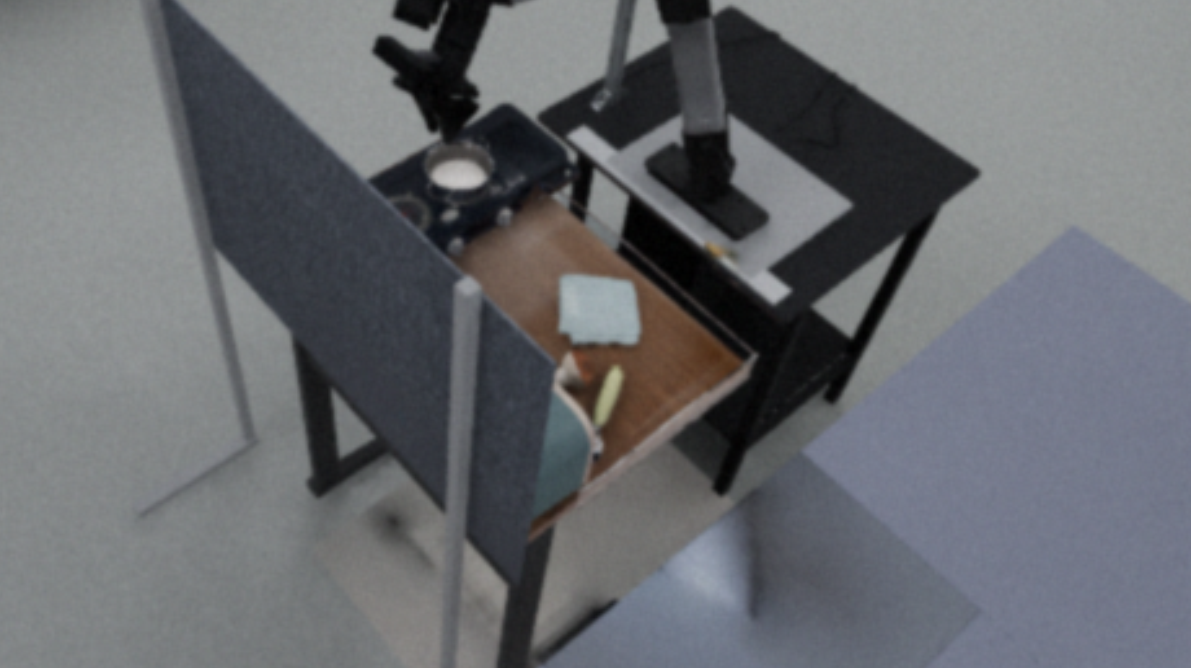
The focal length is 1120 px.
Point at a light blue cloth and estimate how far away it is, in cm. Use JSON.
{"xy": [612, 319], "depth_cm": 153.1}
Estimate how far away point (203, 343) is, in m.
2.325
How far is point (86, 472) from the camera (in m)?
2.128
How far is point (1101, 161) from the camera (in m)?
2.766
